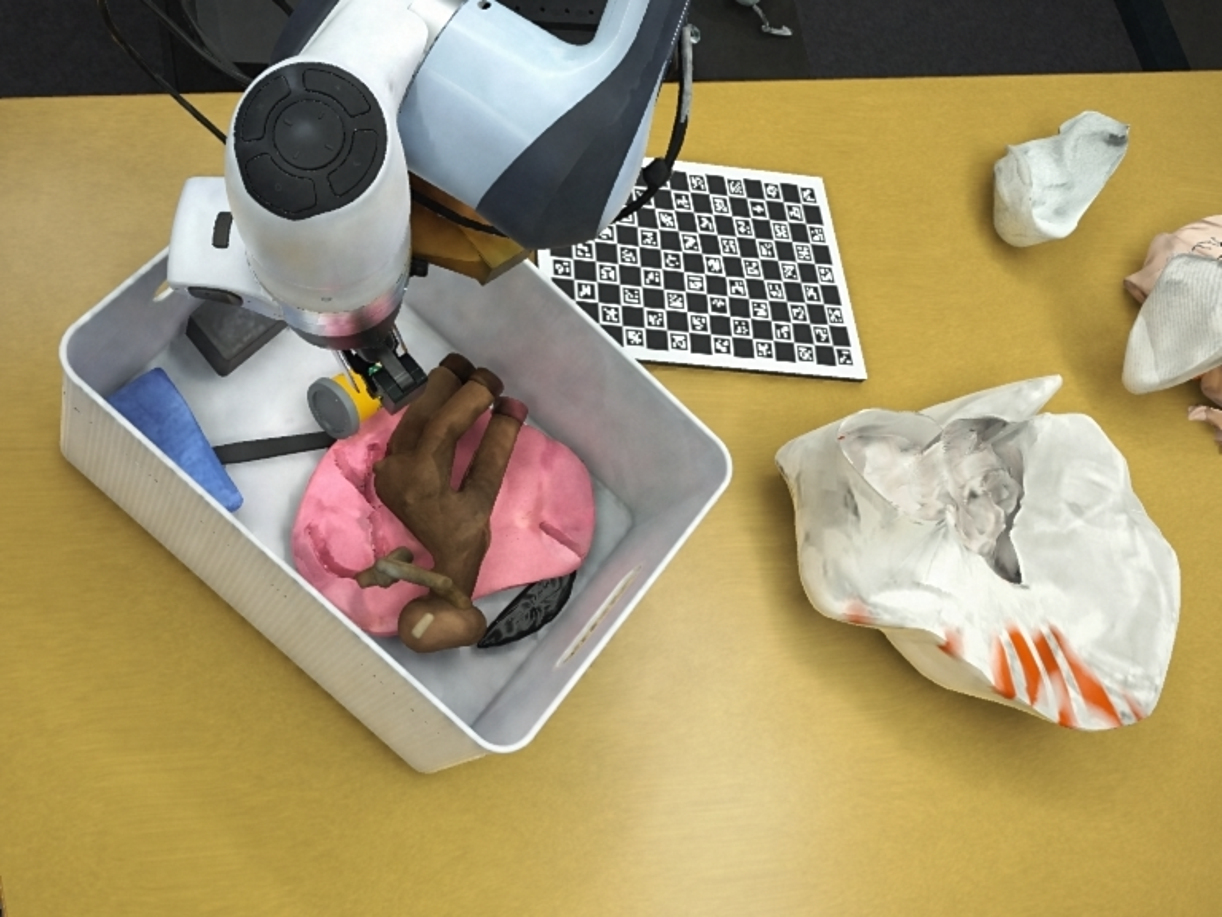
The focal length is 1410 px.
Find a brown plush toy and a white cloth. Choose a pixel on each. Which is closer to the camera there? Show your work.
Brown plush toy: pixel (428, 452), depth: about 102.2 cm
White cloth: pixel (1079, 171), depth: about 142.1 cm
Compare the depths: 102.2 < 142.1
Answer: brown plush toy
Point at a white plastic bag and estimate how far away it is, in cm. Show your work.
Position in the image: (996, 511)
Opposite edges: (955, 399), (1012, 706)
Span in pixels = sqrt((1012 - 955)^2 + (706 - 399)^2) = 312 px
Physical span: about 28.0 cm
Distance = focal length * physical span / span in pixels = 1410 * 28.0 / 312 = 126.5 cm
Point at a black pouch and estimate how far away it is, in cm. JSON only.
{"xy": [543, 594], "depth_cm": 108.1}
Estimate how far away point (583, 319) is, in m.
1.009
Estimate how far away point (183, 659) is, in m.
0.976
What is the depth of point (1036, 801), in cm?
121.7
